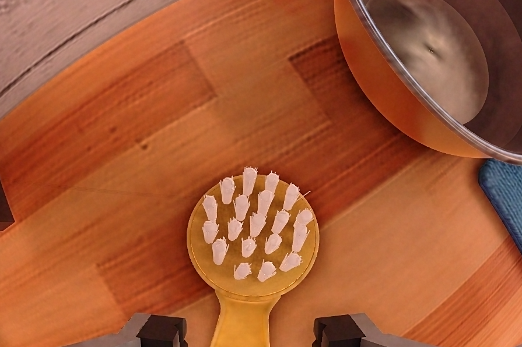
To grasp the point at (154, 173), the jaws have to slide left.
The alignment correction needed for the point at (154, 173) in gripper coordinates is 3.4 centimeters to the left and 4.9 centimeters up.
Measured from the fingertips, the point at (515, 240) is 12.5 centimeters away.
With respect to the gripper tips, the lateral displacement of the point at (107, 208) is 5.3 centimeters to the left.
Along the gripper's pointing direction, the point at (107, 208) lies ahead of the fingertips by 2.2 centimeters.
